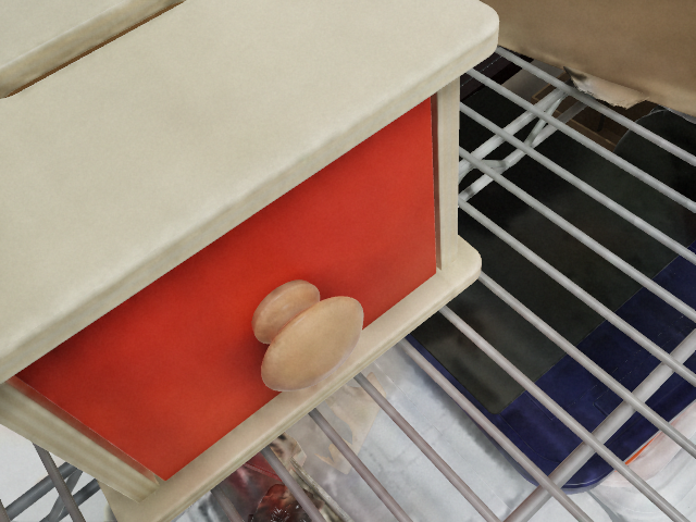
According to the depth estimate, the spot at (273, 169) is 5.0 inches from the camera.
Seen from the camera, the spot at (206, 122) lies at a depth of 5.4 inches.
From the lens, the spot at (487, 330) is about 24.0 inches away.
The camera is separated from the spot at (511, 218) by 26.7 inches.
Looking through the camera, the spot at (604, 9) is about 10.2 inches away.
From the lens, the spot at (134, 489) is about 7.4 inches away.
